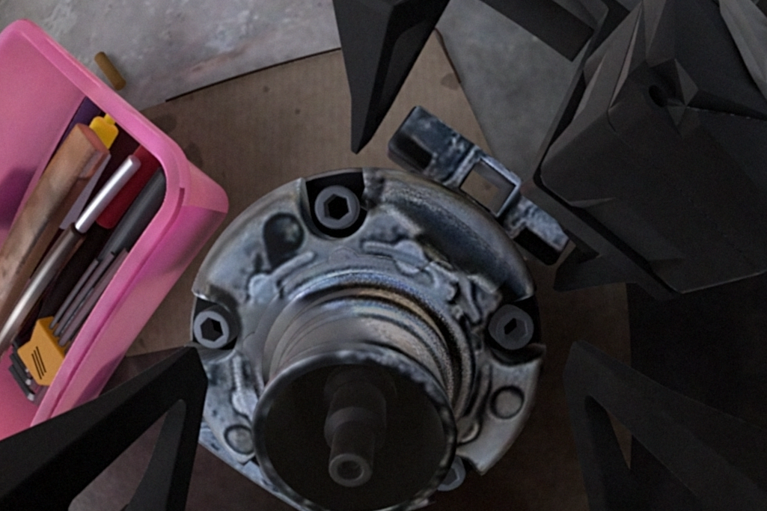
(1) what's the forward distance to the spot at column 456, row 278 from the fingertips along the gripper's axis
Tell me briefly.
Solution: Around 21 millimetres forward.
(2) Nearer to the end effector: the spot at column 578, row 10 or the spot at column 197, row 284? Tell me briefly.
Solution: Looks like the spot at column 197, row 284.
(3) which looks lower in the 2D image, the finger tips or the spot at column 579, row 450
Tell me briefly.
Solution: The spot at column 579, row 450 is lower in the 2D image.
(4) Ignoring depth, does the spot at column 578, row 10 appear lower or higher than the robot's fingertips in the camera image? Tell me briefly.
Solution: In the camera image, the spot at column 578, row 10 appears higher than the robot's fingertips.
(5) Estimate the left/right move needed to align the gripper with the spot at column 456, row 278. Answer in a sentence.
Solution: It's 20 millimetres right.
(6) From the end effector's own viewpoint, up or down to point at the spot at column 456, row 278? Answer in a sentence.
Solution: I'd say up.
